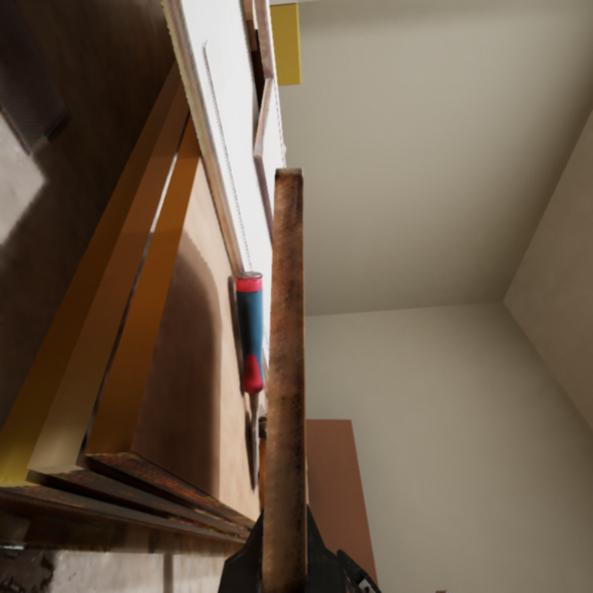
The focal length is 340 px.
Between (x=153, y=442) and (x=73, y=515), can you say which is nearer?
(x=153, y=442)

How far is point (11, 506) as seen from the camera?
23.4cm

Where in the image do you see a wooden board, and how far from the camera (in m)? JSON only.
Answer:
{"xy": [279, 459], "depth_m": 0.117}

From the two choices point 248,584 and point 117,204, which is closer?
point 248,584

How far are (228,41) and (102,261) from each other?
33.1 cm

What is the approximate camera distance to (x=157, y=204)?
0.246 metres

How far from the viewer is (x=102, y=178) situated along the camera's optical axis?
0.379m

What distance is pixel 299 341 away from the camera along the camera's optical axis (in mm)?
133

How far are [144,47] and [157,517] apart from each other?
2.057ft

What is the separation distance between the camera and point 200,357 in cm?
24.9

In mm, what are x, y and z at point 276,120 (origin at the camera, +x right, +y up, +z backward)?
(-39, 348, -676)

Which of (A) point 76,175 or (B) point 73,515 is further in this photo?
(A) point 76,175

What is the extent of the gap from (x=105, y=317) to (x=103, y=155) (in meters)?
0.287

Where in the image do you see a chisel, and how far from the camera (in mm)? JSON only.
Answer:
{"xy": [254, 310], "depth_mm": 361}

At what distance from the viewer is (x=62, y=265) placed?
305mm

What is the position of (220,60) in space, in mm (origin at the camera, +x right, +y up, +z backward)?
(-75, 232, -336)

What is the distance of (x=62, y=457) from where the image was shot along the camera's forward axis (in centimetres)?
14.2

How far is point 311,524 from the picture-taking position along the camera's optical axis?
128 mm

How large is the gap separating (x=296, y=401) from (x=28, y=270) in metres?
0.258
